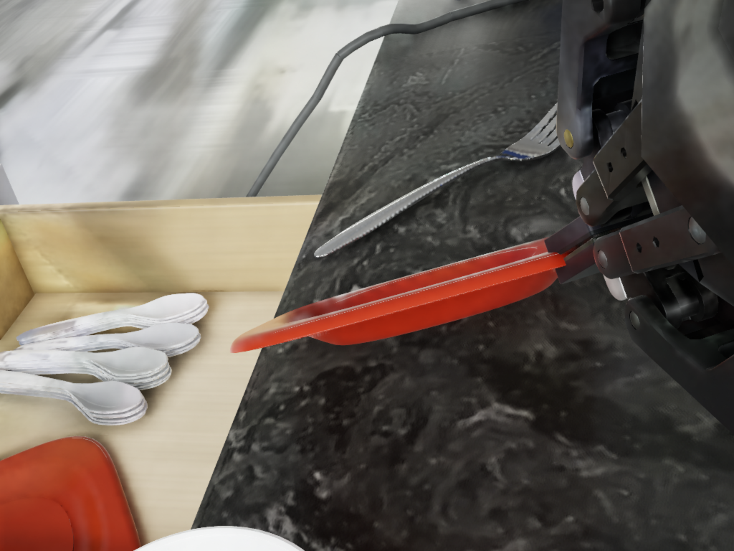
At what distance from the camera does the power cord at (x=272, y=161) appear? 72 centimeters
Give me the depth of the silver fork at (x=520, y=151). 51 centimeters
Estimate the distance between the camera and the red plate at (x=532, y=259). 27 centimeters
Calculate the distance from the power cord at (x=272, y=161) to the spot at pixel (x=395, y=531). 46 centimeters
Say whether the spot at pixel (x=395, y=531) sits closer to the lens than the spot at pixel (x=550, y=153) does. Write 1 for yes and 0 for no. 1
